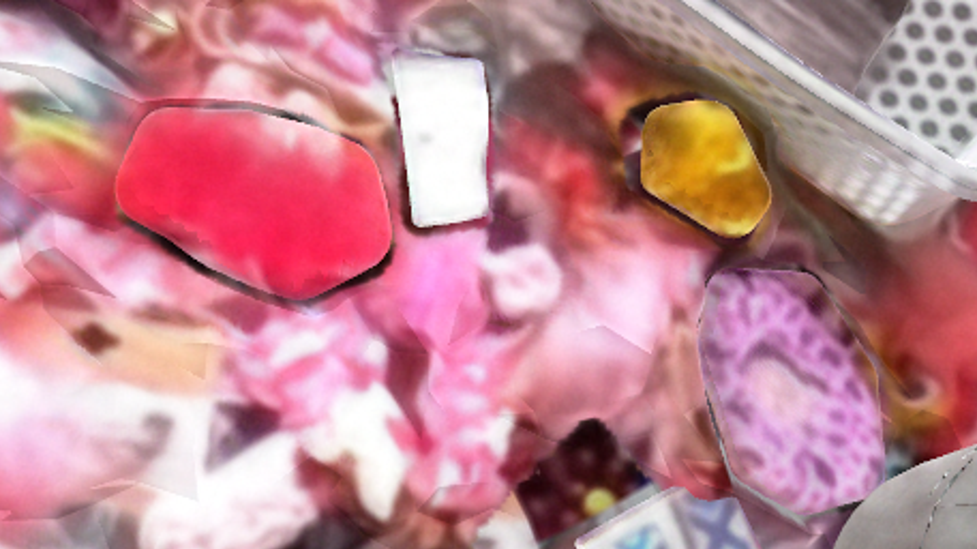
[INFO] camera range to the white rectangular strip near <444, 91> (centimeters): 53.9
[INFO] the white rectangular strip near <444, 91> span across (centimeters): 3.3
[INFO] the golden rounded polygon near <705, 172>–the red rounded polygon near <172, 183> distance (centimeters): 19.8
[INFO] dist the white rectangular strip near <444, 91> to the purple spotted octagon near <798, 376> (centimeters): 17.7
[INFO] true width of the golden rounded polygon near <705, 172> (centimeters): 5.6
